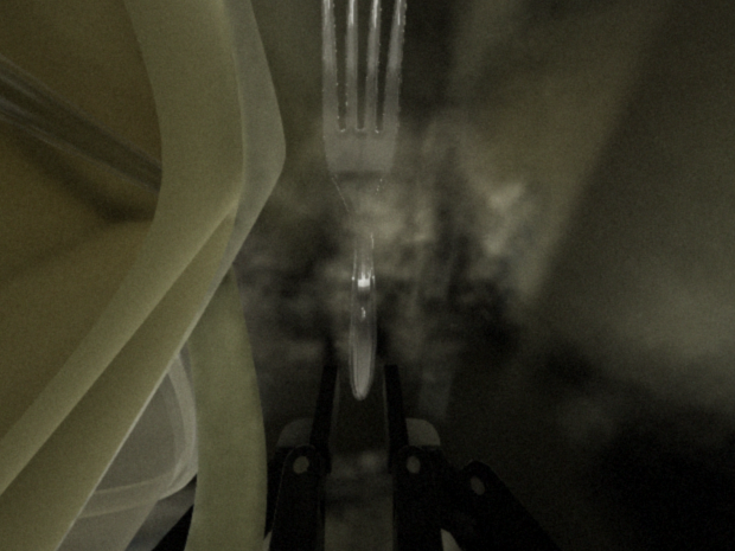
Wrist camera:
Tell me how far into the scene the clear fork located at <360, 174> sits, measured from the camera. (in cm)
8.4 centimeters
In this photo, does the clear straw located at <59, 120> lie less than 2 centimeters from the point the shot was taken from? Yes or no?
no
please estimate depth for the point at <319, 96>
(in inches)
2.9 inches
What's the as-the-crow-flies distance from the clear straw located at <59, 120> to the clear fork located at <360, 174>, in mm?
67 millimeters
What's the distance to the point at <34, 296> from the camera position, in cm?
4.6 centimeters
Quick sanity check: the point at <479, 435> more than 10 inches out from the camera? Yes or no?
no
